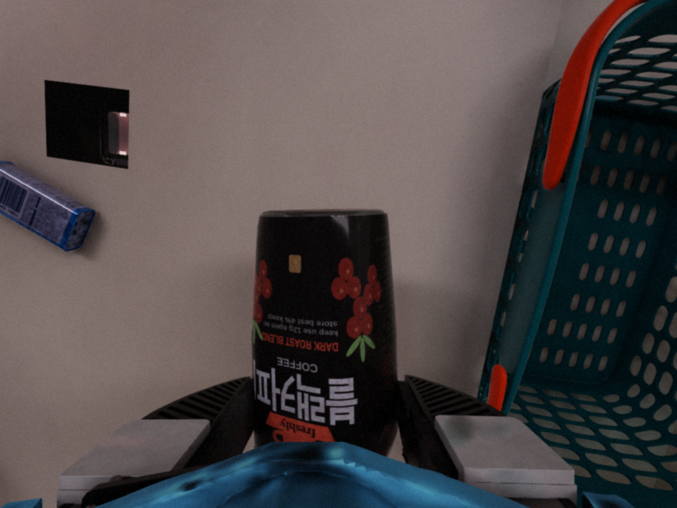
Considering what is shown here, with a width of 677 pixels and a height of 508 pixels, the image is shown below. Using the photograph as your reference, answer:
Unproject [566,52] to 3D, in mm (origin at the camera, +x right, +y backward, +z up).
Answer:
(242, -381, 214)

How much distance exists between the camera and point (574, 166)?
0.206 meters

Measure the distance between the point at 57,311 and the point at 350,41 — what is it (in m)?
0.341

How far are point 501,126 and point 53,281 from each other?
0.397 m

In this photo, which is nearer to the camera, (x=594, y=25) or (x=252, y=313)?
(x=252, y=313)

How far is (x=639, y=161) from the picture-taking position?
15.47 inches

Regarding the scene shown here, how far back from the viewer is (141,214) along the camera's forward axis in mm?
300

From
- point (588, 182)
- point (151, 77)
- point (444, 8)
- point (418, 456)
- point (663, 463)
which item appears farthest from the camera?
point (663, 463)

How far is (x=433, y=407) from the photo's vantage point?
5.81 inches

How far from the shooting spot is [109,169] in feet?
0.967

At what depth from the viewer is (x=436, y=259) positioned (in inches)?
11.33

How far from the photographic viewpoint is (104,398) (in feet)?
1.113

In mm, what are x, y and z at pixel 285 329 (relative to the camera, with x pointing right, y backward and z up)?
(-22, -151, -32)

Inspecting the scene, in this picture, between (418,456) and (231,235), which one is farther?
(231,235)

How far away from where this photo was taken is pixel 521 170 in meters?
0.269

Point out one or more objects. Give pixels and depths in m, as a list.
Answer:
- teal basket [568,204]: 0.209 m
- dark bottle [342,312]: 0.143 m
- small blue box [16,182]: 0.282 m

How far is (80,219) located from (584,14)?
0.522 m

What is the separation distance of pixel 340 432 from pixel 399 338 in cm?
16.4
